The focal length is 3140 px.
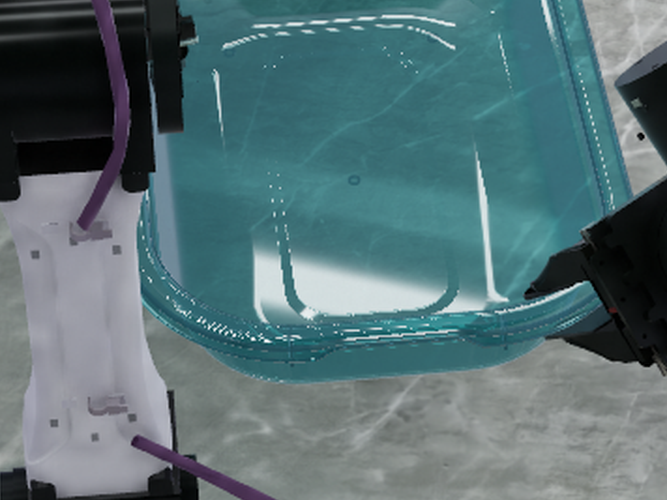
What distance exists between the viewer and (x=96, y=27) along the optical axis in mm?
1196

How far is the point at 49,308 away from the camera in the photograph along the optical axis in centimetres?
128.6

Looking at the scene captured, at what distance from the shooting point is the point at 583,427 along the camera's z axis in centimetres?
158.5

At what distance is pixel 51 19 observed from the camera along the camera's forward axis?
1.197 m

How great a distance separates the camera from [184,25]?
5.259 feet

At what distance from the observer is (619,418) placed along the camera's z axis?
158.9 cm

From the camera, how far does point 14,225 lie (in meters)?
1.253
